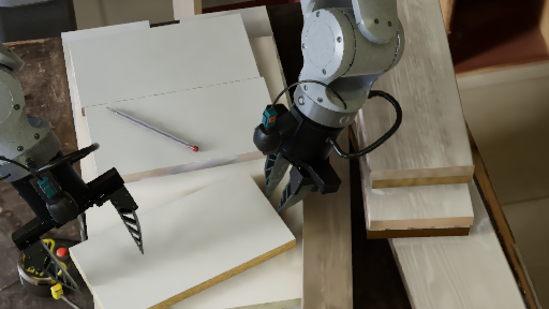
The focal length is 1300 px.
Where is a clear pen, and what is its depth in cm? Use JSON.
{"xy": [148, 128], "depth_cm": 167.4}
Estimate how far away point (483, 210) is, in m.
1.623
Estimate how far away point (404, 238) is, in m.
1.595
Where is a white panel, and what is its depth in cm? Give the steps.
Position in the image: (209, 46)
Edges: (75, 79), (248, 40)
Span in pixels = sqrt((248 - 75)**2 + (79 - 40)**2) = 177 px
Actual span ~ 24.1 cm
Distance from the camera = focal length * actual span / span in pixels = 1300 * 24.1 / 177 = 177.0 cm
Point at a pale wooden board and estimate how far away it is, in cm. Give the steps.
Position in the image: (433, 203)
Edges: (364, 192), (468, 187)
Span in pixels = sqrt((468 - 364)**2 + (192 - 187)**2) = 104 px
Actual span ~ 12.8 cm
Distance from the camera = focal length * actual span / span in pixels = 1300 * 12.8 / 104 = 160.0 cm
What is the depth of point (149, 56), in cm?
176.5
